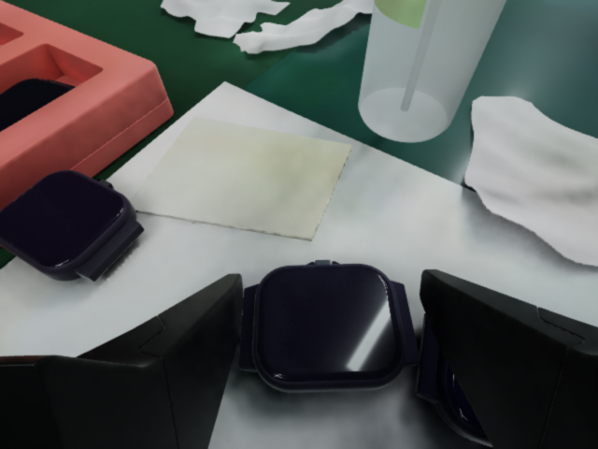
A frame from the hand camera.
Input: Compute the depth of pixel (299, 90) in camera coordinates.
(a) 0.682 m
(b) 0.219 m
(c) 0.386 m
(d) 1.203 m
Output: b
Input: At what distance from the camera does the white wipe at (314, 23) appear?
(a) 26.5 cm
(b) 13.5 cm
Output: a
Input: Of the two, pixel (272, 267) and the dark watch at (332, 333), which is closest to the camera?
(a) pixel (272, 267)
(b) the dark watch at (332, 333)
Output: b
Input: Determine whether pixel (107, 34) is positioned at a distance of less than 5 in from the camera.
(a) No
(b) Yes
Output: a
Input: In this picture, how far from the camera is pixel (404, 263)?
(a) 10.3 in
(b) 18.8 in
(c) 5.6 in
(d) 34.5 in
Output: c
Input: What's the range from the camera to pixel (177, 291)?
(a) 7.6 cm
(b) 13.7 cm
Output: b
